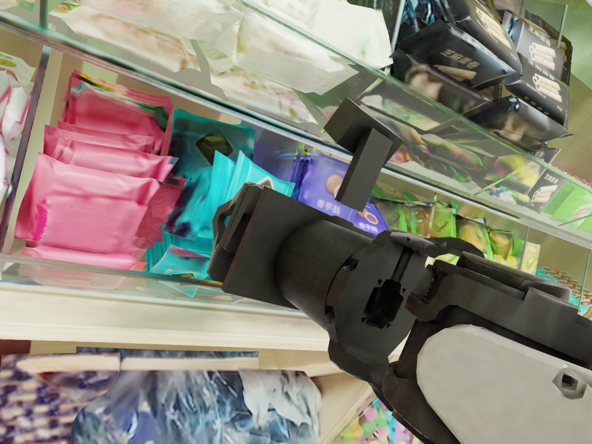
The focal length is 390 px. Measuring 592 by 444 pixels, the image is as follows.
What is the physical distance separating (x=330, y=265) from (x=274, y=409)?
37.4 centimetres

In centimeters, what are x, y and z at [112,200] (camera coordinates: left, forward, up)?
(13.3, 27.9, 1.6)

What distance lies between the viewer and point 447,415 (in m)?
0.113

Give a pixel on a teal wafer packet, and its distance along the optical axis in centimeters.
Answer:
[184, 267], 29.3 centimeters

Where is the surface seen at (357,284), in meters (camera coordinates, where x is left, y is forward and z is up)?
(-0.029, 0.182, -0.030)

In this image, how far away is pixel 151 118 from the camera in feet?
1.100

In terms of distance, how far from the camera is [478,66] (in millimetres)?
270

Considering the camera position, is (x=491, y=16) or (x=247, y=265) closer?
(x=247, y=265)

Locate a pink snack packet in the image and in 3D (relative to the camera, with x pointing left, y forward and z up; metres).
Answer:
(103, 203), at (0.138, 0.277, 0.013)

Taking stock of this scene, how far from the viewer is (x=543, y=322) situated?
11.8cm

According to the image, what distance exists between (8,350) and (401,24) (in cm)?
48.8

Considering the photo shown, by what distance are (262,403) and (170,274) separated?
264mm

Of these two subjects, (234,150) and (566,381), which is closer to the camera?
(566,381)

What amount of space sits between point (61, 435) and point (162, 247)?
0.236 m

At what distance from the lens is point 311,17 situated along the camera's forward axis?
268mm

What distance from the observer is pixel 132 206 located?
290 millimetres

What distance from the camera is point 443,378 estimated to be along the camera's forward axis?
11.6cm

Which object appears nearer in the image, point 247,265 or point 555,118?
point 247,265

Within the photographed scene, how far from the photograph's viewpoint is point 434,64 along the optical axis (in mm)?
272
